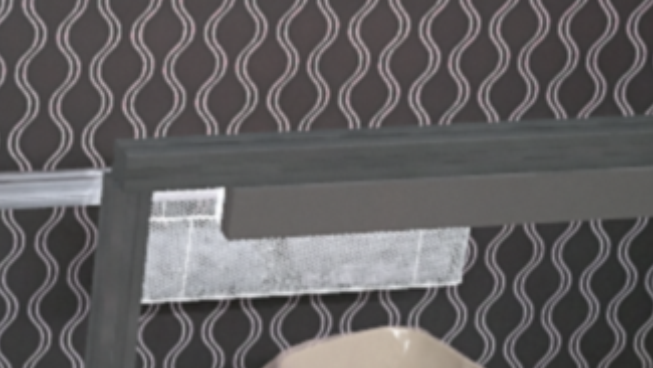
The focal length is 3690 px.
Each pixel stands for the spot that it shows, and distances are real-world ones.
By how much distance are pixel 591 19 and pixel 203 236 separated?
0.502m

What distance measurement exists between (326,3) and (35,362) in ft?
1.650

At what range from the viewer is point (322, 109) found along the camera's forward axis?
13.086 ft

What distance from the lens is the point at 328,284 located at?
154.16 inches

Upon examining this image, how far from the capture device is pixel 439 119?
404.4 cm

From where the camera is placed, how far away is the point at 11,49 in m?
3.819

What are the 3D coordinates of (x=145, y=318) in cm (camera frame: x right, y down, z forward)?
(-19.7, 14.7, 402.4)

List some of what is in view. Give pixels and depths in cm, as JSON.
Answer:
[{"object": "white mesh basket", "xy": [274, 242], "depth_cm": 398.1}]

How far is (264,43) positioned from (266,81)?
0.149 ft

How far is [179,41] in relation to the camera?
3890mm

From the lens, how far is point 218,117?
394.8cm

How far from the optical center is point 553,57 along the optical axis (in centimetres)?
405.7

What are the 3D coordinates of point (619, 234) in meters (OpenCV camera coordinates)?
(0.331, 0.057, 4.192)

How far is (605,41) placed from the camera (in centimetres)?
407.0
